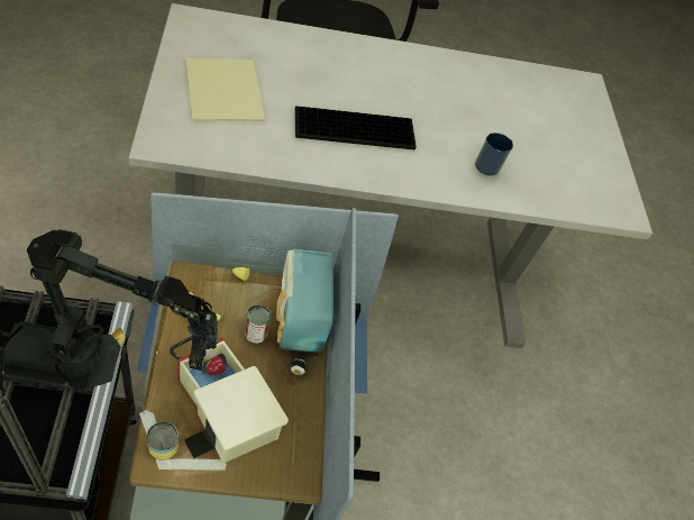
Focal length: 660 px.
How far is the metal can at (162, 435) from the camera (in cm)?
140.5
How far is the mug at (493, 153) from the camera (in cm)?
182.7
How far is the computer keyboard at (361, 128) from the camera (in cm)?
196.4
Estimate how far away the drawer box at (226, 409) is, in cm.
142.2
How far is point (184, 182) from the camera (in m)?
2.29
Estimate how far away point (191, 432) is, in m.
1.44
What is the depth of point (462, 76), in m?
2.18
